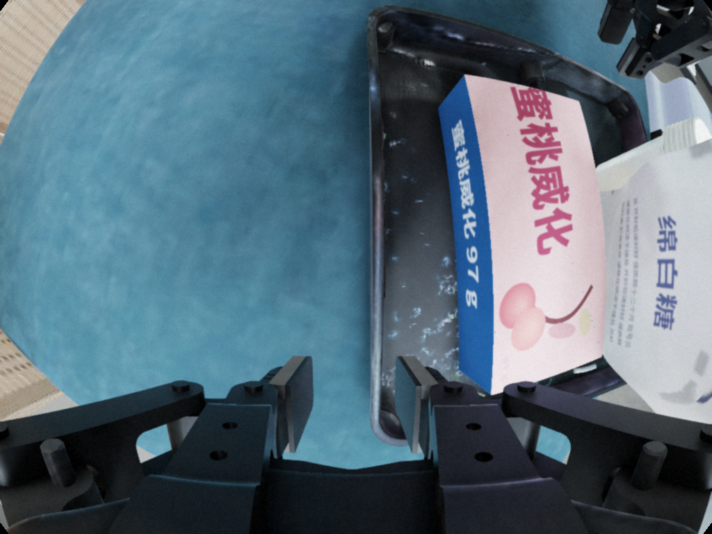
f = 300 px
Query: gap between jaw tips and the spot at column 580, row 261?
Result: 152 millimeters
Query: State the distance between the gripper fingertips and the spot at column 58, row 338.
Result: 255 millimeters
Query: What's the distance from my viewpoint to the spot at column 290, row 156?
Result: 180 millimeters
Query: so is the spot at column 290, row 156 left of the tool tip or what
(yes/no)
Result: yes
Query: For the hand to aim right at the spot at column 290, row 156, up or down according to its camera?
Result: up
